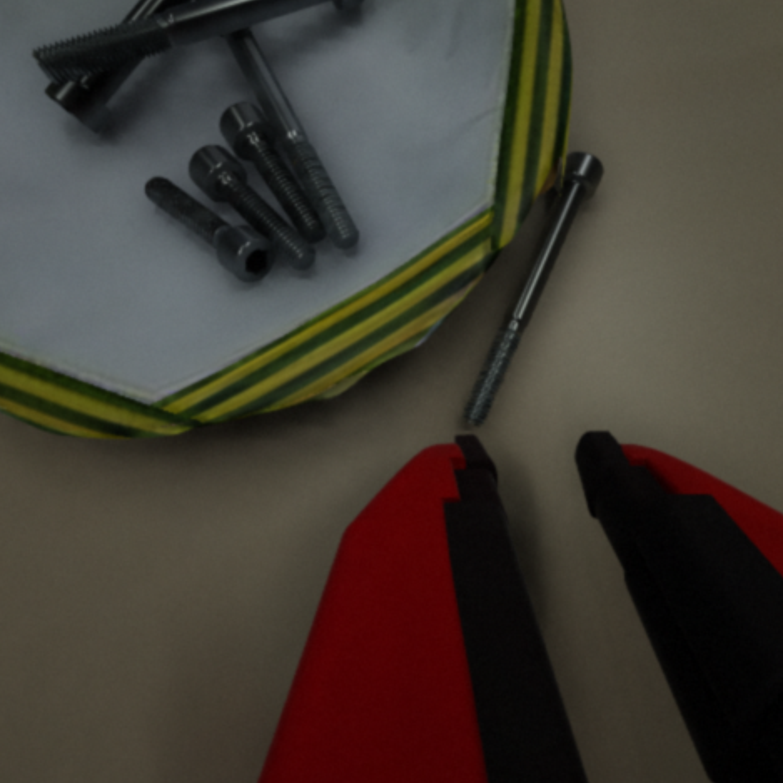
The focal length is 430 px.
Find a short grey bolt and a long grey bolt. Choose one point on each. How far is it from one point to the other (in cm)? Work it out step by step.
Short grey bolt: pixel (231, 244), depth ≈ 8.2 cm
Long grey bolt: pixel (586, 166), depth ≈ 9.5 cm
Difference across the image ≈ 7.6 cm
Depth difference = 9.5 - 8.2 = 1.3 cm
Total distance = √(difference across the image² + depth difference²) = √(7.6² + 1.3²) = 7.7 cm
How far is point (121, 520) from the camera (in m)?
0.097
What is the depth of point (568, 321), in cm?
10.2
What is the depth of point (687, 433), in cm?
9.9
